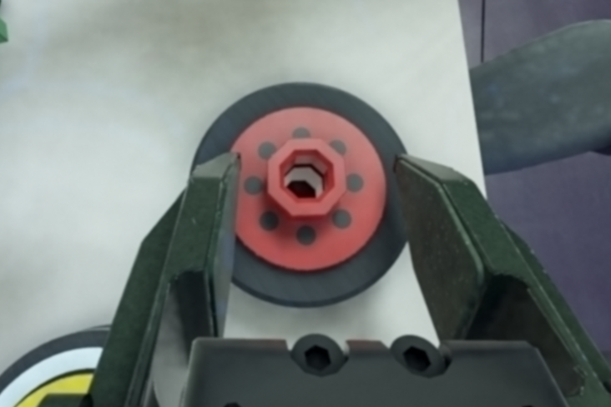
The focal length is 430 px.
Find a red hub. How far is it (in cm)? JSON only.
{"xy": [267, 198], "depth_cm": 13.0}
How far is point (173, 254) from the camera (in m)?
0.074
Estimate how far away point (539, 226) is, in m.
0.941
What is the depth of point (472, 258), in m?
0.076
